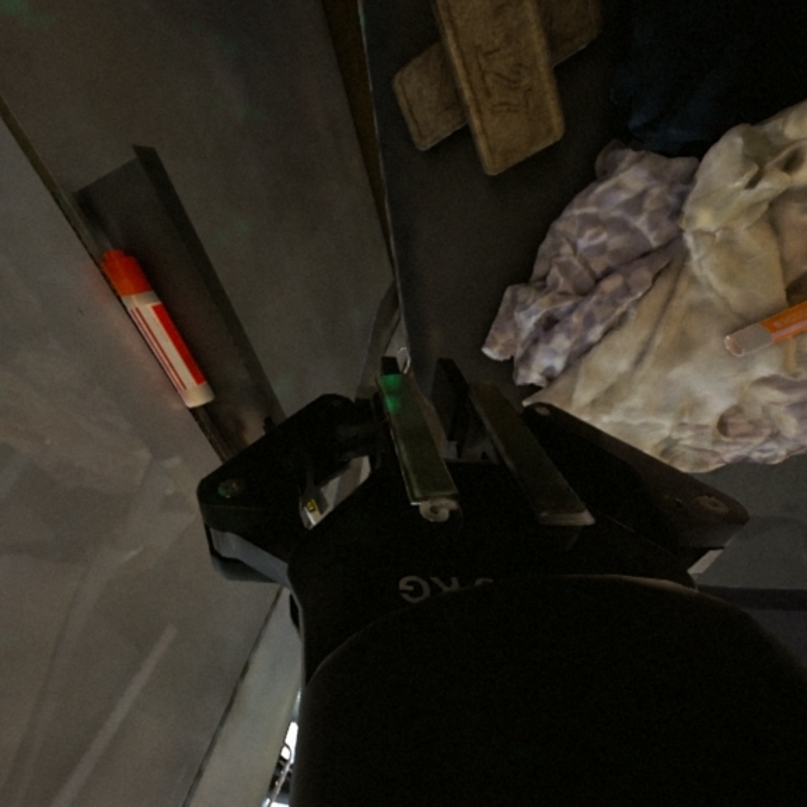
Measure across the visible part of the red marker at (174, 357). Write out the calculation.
Physical size ≈ 9.5 cm
Edge pixels: (137, 294), (202, 403)
Size in pixels = √((202 − 137)² + (403 − 294)²) = 127 px
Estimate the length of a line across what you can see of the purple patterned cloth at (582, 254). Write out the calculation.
Physical size ≈ 8.8 cm
Edge pixels: (548, 231), (641, 294)
Size in pixels = √((641 − 548)² + (294 − 231)²) = 112 px
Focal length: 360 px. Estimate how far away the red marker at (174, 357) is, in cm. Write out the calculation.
Distance from the camera = focal length × physical size / size in pixels = 360 × 9.5 / 127 = 26.9 cm
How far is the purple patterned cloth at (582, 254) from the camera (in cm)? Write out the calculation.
Distance from the camera = focal length × physical size / size in pixels = 360 × 8.8 / 112 = 28.3 cm
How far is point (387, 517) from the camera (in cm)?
8.1
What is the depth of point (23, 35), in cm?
22.9
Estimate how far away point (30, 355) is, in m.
0.211
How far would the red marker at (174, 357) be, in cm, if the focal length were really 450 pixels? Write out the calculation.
Distance from the camera = focal length × physical size / size in pixels = 450 × 9.5 / 127 = 33.7 cm
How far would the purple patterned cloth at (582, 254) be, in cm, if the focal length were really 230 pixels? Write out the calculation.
Distance from the camera = focal length × physical size / size in pixels = 230 × 8.8 / 112 = 18.1 cm
